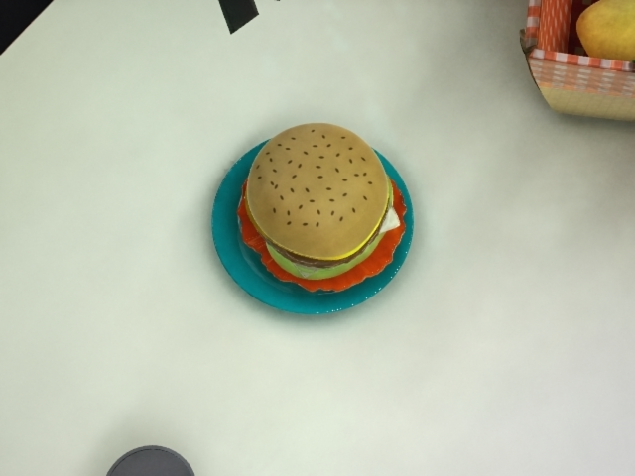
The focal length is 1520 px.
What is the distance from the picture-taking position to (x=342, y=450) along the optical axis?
72.1 cm

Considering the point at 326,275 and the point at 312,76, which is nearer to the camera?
the point at 326,275

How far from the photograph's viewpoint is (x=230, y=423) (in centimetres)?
72.8

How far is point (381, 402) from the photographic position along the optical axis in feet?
2.389

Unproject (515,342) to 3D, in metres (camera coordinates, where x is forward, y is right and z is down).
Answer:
(0.736, 0.096, 0.051)

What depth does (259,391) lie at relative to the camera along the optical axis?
28.85 inches

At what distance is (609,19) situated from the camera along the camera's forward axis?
0.722 meters

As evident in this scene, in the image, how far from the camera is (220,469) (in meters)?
0.720

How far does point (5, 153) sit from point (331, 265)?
7.52 inches

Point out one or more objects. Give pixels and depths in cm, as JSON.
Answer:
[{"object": "toy hamburger", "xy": [321, 184], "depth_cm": 69.2}, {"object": "toy food", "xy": [372, 265], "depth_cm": 72.7}]

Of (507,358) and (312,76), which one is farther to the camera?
(312,76)

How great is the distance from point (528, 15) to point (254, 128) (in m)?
0.166

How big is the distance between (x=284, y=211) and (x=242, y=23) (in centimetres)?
15.2

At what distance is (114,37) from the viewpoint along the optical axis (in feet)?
2.638

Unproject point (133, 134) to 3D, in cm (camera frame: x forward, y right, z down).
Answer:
(78.4, -9.5, -5.4)

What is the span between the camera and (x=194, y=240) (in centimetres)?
76.2

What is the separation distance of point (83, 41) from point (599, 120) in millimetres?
273
